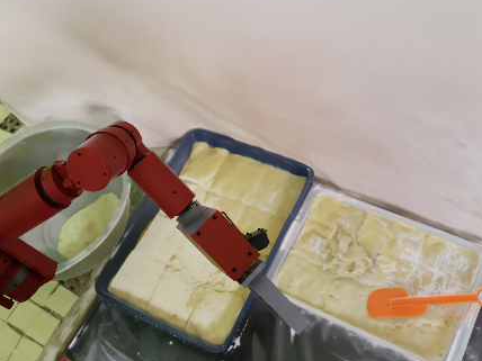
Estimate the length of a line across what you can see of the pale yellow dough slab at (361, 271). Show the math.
True size ≈ 27.3 cm
Edges: (293, 245), (463, 310)
Apparent size = √((463 - 293)² + (310 - 245)²) = 182 px
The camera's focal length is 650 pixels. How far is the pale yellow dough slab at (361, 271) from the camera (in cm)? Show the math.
Depth = focal length · true size / apparent size = 650 · 27.3 / 182 = 97.5 cm
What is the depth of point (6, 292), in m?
0.885
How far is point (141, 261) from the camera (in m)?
1.094
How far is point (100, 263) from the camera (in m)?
1.113
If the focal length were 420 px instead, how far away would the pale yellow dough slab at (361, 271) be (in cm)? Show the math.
Depth = focal length · true size / apparent size = 420 · 27.3 / 182 = 63.0 cm
